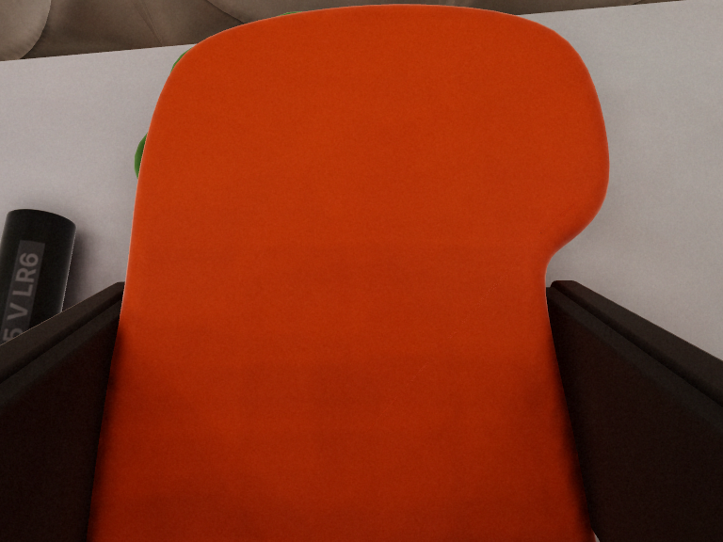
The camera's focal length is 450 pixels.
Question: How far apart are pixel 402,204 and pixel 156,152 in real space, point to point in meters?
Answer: 0.035

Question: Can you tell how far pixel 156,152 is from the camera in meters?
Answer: 0.061

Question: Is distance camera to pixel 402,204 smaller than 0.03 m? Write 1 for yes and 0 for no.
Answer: 0

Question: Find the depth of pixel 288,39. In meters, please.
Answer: 0.066

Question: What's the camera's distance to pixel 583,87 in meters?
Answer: 0.067

